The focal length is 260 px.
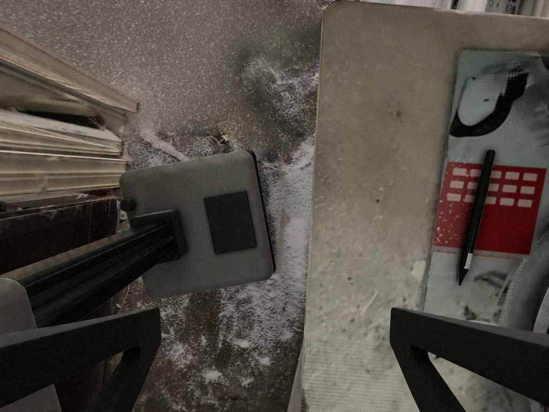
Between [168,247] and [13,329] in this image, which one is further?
[168,247]

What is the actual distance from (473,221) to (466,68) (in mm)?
141

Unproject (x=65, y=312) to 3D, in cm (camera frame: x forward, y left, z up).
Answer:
(40.1, 32.4, -16.5)

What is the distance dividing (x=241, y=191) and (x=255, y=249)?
20.8cm

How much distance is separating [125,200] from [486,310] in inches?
36.48

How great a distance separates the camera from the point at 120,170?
1033 millimetres

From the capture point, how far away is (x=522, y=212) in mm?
247

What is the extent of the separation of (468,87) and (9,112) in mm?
874

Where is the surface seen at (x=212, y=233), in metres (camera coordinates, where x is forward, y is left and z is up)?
(0.888, 0.212, -0.095)

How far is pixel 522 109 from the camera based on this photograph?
0.785 feet

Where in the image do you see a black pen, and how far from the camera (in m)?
[472, 235], 0.242 m

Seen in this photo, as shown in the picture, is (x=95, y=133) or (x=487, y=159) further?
(x=95, y=133)

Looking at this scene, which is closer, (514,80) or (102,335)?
(102,335)

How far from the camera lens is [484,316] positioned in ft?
0.843

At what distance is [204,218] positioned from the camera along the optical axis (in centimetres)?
89.0

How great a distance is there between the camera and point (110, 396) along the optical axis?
74mm

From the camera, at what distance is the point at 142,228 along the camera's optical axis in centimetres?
71.1

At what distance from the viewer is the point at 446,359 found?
6.7cm
